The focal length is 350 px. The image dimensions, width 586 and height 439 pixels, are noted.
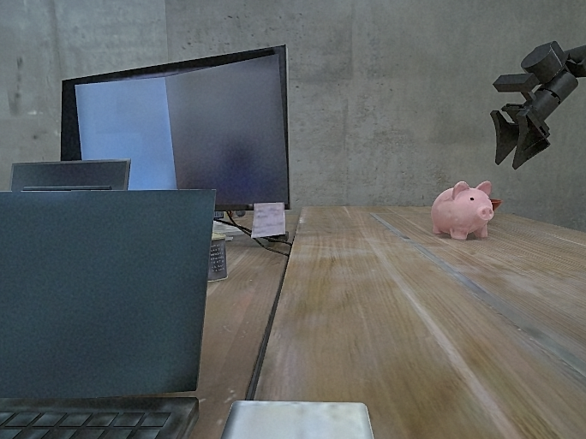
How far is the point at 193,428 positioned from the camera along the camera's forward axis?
27.9 centimetres

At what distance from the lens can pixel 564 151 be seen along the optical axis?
141.4 centimetres

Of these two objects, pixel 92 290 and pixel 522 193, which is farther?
pixel 522 193

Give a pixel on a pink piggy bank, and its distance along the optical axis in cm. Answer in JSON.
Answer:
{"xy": [472, 216], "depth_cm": 78.1}

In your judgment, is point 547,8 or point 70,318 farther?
point 547,8

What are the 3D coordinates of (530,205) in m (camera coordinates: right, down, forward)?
(0.972, -0.056, 1.451)

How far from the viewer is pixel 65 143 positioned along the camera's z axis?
90.6 centimetres

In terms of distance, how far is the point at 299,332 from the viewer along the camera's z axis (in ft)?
1.194

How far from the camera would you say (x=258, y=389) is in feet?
0.887

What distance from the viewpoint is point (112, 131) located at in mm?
882

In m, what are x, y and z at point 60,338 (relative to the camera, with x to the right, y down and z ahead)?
(-0.204, 0.105, 0.308)

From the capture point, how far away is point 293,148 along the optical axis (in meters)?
1.484

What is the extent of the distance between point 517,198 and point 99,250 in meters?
1.572

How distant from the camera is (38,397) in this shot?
0.291 m

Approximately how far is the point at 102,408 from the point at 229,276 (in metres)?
0.399

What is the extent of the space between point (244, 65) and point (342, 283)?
574 millimetres

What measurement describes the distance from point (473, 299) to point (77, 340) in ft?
1.449
